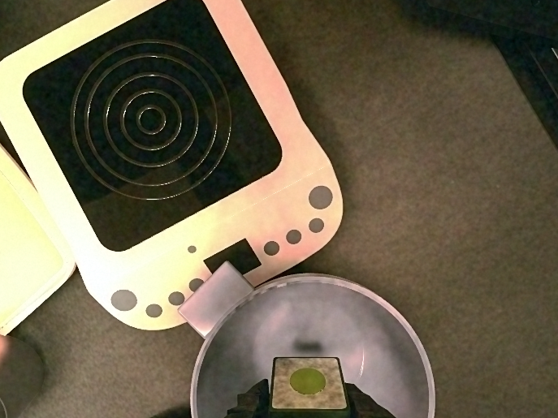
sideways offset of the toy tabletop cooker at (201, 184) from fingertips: Left by 5.8 centimeters
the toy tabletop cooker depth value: 16.9 centimeters
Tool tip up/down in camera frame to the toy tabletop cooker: Up
